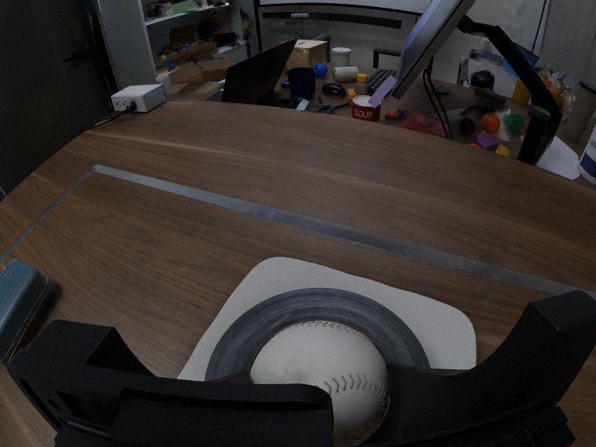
### Does the TCP fall short of the blue box at (29, 332) after 100 mm along its heading? Return a boolean.
False

### From the wrist camera, does the blue box at (29, 332) show up left or right of the gripper?
Left

